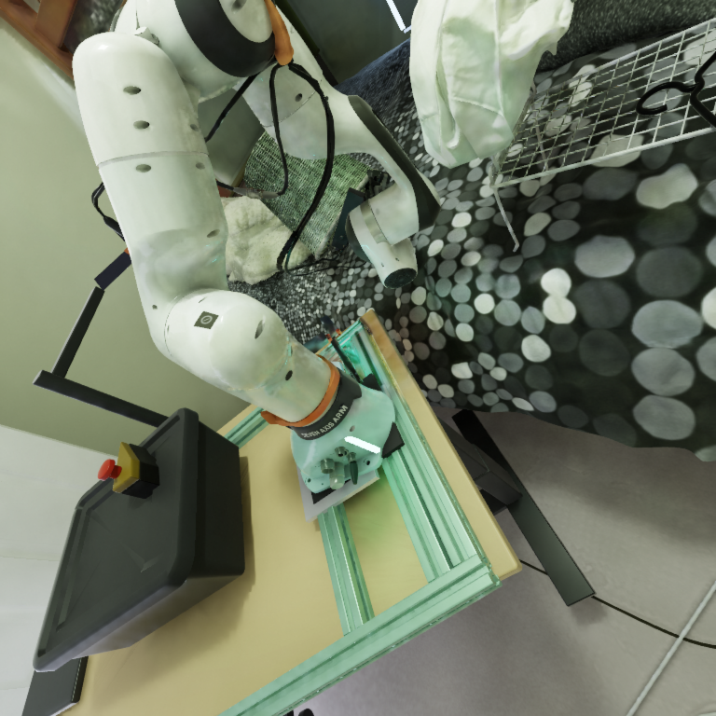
**Question:** In terms of depth, which comes first from the camera: the white cloth near column 459, row 110 or the spot at column 617, row 292?
**Answer:** Looks like the white cloth near column 459, row 110.

**Question:** I'm checking: the white wire shelf rack near column 640, row 147 further than 200 mm from the camera? Return a boolean.
**Answer:** true

**Question:** I want to know how far the spot at column 157, row 609 is from the camera. I need it in millimeters.
**Answer:** Maybe 666 mm.

**Question:** Tell me how far into the scene the black clothes hanger near column 695, row 94 sits, measured from the camera. I need it in millimeters.
**Answer:** 459 mm.

**Question:** What is the depth value of the thin white rod near column 714, row 585? I need it in millimeters.
**Answer:** Roughly 897 mm.

**Question:** So how much further back is the spot at column 275, row 223 than the spot at column 702, row 207, then? I need it in millimeters.
**Answer:** 880 mm, approximately.

**Question:** the spot at column 477, row 429 further than 2000 mm from cam
Return a boolean.
**Answer:** false

